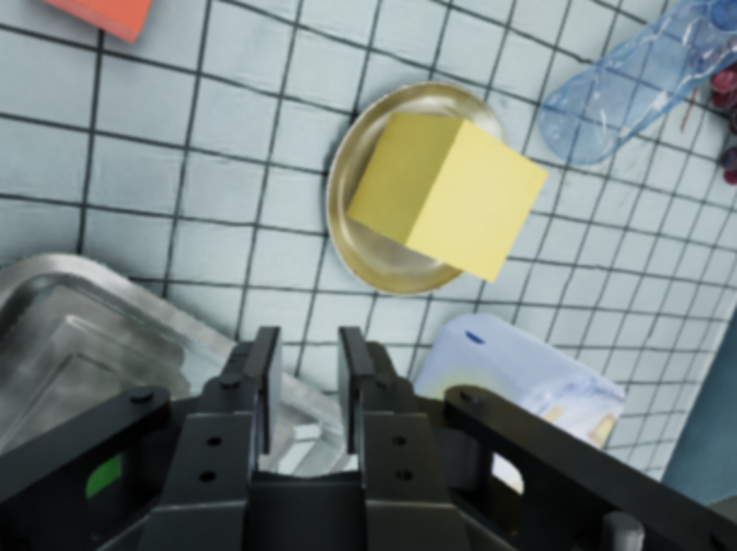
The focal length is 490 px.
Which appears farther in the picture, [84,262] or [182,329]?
[182,329]

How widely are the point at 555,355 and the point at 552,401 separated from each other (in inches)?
1.64

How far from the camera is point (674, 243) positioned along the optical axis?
0.485m

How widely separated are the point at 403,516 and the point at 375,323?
0.287 metres

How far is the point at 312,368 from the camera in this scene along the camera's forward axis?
0.337 m

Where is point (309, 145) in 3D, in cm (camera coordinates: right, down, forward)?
(-3.6, -7.7, 28.4)

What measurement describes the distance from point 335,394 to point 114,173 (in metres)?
0.208

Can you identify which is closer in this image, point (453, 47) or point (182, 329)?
point (182, 329)

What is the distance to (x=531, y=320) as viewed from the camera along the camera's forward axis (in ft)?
1.410

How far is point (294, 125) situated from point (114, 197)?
0.106 metres

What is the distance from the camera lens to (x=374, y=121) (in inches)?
11.55

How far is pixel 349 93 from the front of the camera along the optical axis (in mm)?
285

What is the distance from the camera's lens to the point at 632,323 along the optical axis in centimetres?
49.9

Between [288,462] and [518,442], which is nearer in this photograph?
[518,442]

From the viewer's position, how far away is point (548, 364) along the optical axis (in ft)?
1.036

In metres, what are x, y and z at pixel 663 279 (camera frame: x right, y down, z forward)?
(0.280, 0.003, 0.495)

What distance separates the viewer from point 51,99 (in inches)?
8.54
